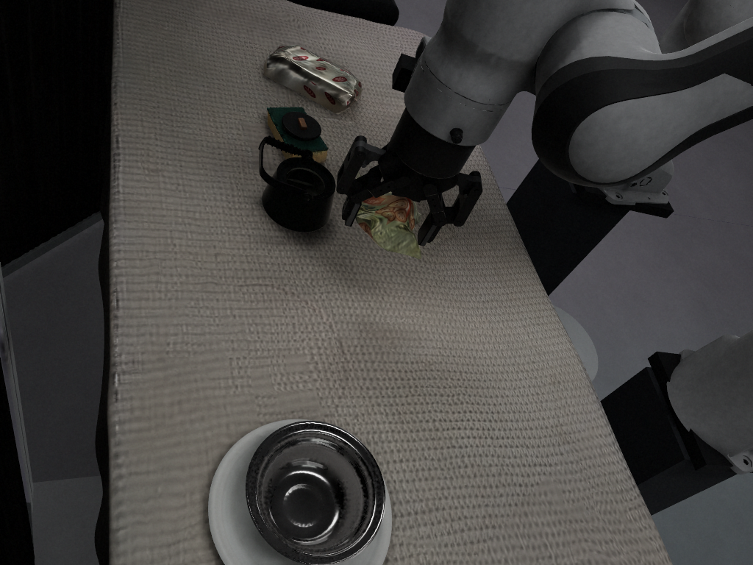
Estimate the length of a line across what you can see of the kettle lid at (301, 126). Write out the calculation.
Actual span ≈ 5.8 cm
Endpoints: (281, 120), (320, 133)
Span in the image = √((320 − 281)² + (133 − 120)²) = 41 px
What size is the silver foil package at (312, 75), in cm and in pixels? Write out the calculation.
Actual span ≈ 15.6 cm
Endpoints: (271, 54), (358, 100)
Span in the image = √((358 − 271)² + (100 − 54)²) = 98 px
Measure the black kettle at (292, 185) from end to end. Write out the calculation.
Actual span ≈ 10.7 cm
Endpoints: (278, 224), (306, 149)
Span in the image = √((306 − 278)² + (224 − 149)²) = 80 px
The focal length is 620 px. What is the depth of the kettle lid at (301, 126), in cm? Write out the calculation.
Distance = focal length × actual span ÷ span in the image = 620 × 5.8 ÷ 41 = 87.7 cm
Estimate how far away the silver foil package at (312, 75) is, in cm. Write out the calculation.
Distance = focal length × actual span ÷ span in the image = 620 × 15.6 ÷ 98 = 98.7 cm
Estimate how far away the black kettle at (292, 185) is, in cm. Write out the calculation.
Distance = focal length × actual span ÷ span in the image = 620 × 10.7 ÷ 80 = 82.9 cm
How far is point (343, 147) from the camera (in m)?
0.961
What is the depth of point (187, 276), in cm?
71.3
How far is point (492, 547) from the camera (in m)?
0.645
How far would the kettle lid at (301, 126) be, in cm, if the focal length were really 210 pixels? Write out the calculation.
Distance = focal length × actual span ÷ span in the image = 210 × 5.8 ÷ 41 = 29.7 cm
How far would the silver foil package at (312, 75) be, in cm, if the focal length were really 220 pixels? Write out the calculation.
Distance = focal length × actual span ÷ span in the image = 220 × 15.6 ÷ 98 = 35.0 cm
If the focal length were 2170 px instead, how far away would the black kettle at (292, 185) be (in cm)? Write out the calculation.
Distance = focal length × actual span ÷ span in the image = 2170 × 10.7 ÷ 80 = 290.2 cm
